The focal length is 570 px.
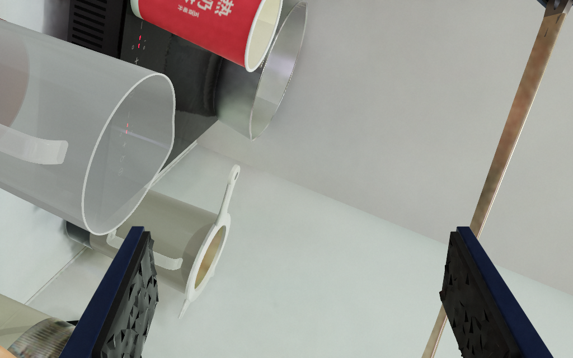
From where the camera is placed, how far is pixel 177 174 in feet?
3.86

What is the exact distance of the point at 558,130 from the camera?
1.05 m

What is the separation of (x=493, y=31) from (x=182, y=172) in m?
0.66

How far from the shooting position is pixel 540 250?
3.833ft

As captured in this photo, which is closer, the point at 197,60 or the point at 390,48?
the point at 197,60

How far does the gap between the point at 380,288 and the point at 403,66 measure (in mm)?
420

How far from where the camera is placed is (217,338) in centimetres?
85.2

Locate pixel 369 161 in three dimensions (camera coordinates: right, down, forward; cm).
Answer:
(17.3, -3.7, 119.0)

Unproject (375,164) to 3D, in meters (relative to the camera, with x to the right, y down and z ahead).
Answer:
(0.187, -0.031, 1.188)

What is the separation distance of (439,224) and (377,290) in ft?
0.84

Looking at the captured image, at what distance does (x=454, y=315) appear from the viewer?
0.16 meters

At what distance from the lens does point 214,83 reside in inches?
35.24

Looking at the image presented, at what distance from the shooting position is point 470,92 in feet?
3.49

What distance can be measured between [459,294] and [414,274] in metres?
0.99

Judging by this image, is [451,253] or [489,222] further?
[489,222]

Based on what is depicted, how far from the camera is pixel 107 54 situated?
1.958ft

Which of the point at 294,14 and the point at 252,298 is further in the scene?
the point at 294,14
